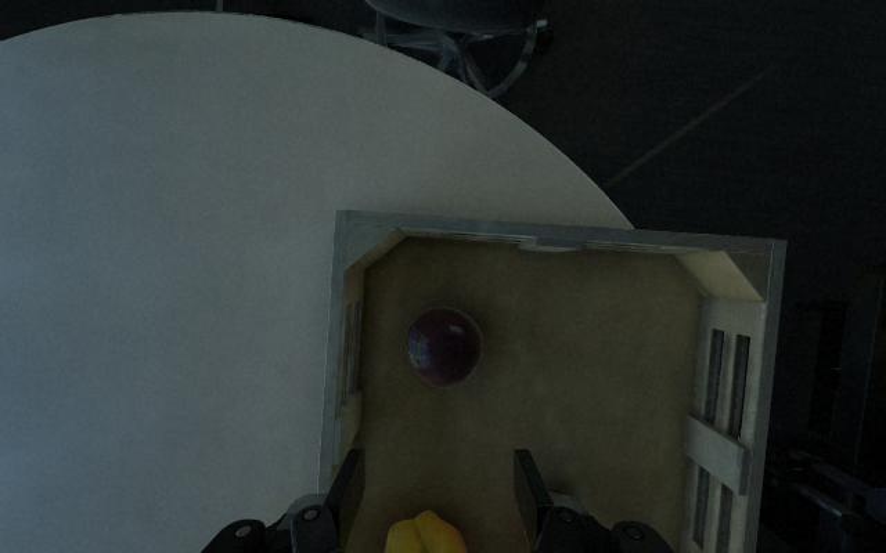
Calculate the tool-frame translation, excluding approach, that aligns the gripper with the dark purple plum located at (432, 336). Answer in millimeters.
left 5 millimeters; up 44 millimeters
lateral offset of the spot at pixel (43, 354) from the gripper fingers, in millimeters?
left 323 millimeters
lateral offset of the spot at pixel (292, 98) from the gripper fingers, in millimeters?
left 116 millimeters
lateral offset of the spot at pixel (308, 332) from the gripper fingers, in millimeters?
left 107 millimeters
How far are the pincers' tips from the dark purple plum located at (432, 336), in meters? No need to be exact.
0.07 meters
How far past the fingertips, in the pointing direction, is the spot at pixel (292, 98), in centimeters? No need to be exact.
12 centimeters
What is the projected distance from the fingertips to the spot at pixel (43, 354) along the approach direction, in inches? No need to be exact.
4 inches
